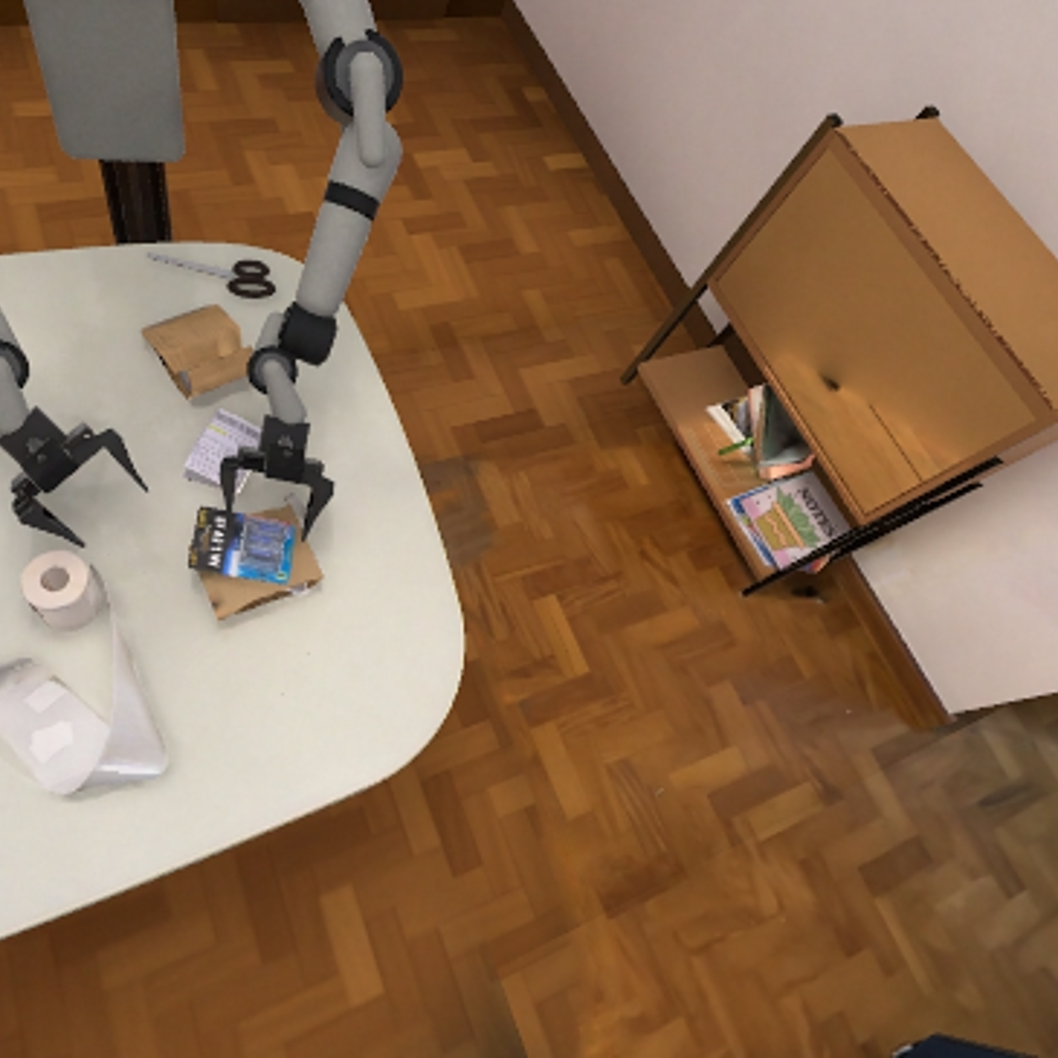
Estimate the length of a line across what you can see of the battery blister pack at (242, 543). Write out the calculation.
True span ≈ 7.5 cm
Opposite edges: (237, 576), (248, 516)
Span in the image = √((248 − 237)² + (576 − 516)²) = 61 px
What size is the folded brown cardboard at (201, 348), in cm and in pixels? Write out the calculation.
True span ≈ 11.9 cm
Opposite edges: (164, 365), (240, 332)
Span in the image = √((240 − 164)² + (365 − 332)²) = 83 px
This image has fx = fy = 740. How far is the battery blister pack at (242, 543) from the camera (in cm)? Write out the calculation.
Distance from the camera = focal length × true span / span in the image = 740 × 7.5 / 61 = 91.0 cm
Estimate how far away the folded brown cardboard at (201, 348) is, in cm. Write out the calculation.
Distance from the camera = focal length × true span / span in the image = 740 × 11.9 / 83 = 106.1 cm
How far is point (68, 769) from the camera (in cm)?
83.8
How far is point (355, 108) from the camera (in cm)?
79.4
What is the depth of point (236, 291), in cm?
116.0
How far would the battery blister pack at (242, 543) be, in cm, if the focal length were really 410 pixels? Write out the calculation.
Distance from the camera = focal length × true span / span in the image = 410 × 7.5 / 61 = 50.4 cm
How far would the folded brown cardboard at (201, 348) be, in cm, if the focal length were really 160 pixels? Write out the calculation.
Distance from the camera = focal length × true span / span in the image = 160 × 11.9 / 83 = 22.9 cm
